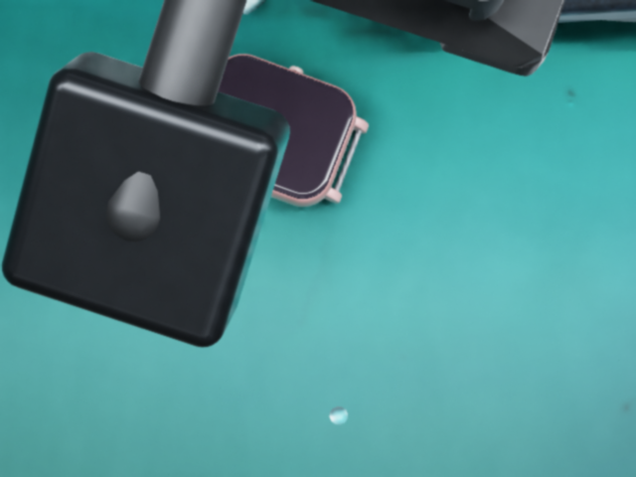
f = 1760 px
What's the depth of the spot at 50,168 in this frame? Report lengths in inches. about 12.1 inches
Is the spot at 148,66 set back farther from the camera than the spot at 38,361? no
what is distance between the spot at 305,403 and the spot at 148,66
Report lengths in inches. about 10.0 inches
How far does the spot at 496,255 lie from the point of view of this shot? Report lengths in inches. about 21.8 inches
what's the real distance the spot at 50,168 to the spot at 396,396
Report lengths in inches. about 10.2 inches
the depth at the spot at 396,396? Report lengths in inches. about 21.5 inches
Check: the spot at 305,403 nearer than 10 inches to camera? no
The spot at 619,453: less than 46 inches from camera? yes
